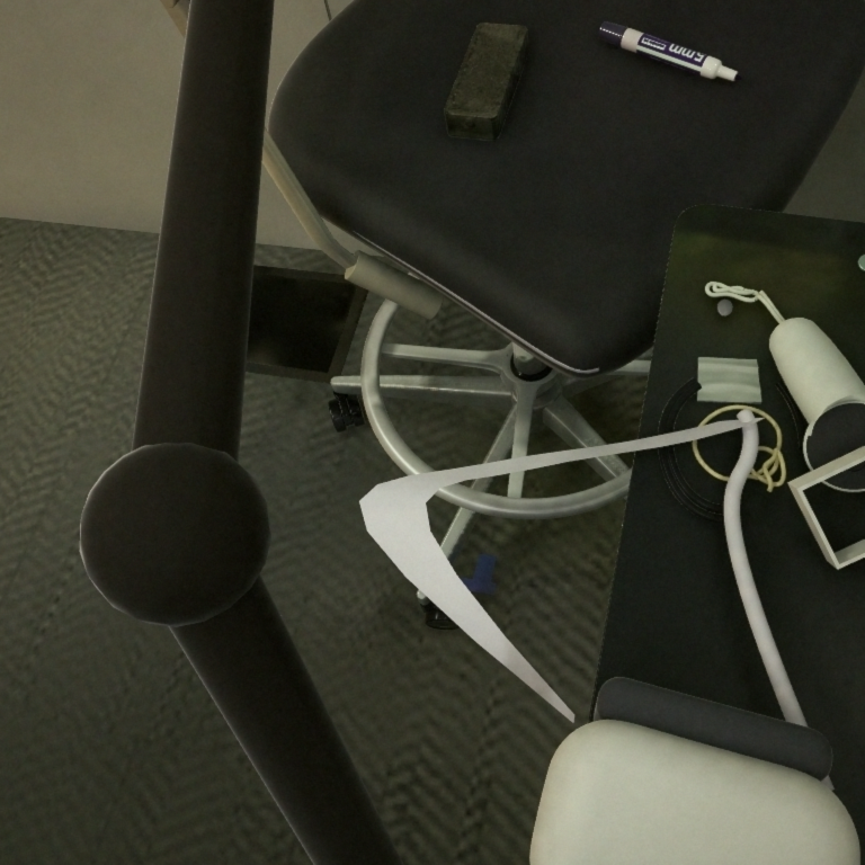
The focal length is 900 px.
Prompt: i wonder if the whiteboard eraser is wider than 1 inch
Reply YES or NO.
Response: YES

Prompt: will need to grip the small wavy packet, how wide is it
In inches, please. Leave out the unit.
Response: 1.5

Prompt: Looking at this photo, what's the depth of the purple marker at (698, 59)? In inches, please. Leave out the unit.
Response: 31.9

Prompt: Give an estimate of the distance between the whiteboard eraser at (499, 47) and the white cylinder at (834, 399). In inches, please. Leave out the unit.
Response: 19.4

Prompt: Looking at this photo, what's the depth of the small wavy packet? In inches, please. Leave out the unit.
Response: 22.8

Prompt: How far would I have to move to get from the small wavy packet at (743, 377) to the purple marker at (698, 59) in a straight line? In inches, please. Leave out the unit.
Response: 15.0

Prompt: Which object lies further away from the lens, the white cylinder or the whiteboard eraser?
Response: whiteboard eraser

